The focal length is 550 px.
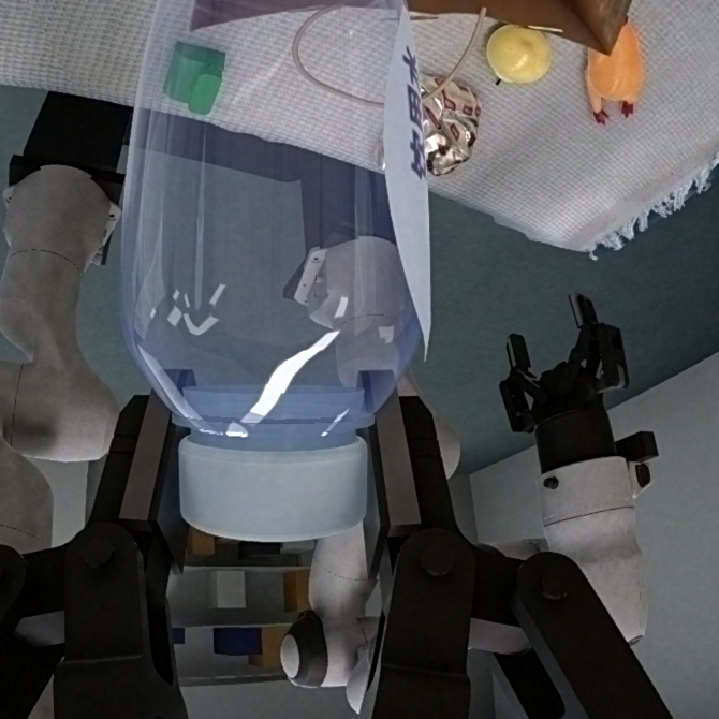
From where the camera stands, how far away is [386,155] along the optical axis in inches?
3.10

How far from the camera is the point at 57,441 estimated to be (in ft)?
1.767

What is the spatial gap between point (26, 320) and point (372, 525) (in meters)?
0.616

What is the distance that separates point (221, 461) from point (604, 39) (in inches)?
14.79

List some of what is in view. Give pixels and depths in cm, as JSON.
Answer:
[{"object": "water bottle", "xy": [221, 272], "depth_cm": 7.5}, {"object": "orange rubber chicken", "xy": [605, 78], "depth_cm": 56.2}, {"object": "pear", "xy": [510, 44], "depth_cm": 52.5}]

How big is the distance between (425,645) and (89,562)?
5.1 centimetres

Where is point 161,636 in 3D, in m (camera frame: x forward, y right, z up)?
(0.084, -0.034, -0.049)

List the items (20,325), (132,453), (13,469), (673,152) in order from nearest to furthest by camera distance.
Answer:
1. (132,453)
2. (13,469)
3. (20,325)
4. (673,152)

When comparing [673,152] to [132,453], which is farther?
[673,152]

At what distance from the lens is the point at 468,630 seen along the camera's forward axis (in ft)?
0.233

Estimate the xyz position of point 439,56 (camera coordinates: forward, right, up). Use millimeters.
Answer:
(593, 103, 365)

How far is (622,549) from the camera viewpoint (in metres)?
0.409

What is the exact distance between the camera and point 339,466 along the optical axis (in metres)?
0.089

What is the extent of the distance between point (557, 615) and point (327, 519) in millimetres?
40

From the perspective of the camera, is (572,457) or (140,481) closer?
(140,481)

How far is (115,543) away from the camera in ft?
0.249

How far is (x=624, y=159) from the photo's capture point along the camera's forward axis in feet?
2.518

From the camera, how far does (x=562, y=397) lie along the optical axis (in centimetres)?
50.0
